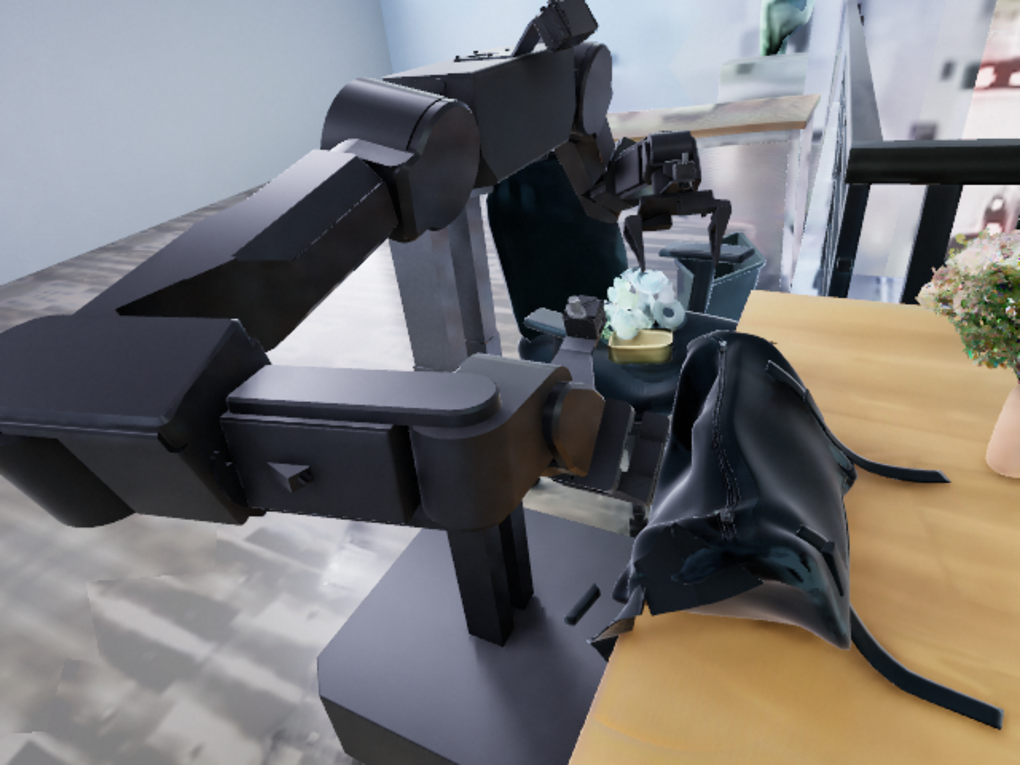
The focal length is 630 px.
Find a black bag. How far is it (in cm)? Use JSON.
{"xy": [741, 404], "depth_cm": 70.6}
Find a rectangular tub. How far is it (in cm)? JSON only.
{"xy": [652, 353], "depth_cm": 169.2}
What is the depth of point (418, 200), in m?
0.564
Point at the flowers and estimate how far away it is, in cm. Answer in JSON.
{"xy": [649, 279], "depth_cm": 182.6}
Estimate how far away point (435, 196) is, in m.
0.589
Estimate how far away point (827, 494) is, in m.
0.695
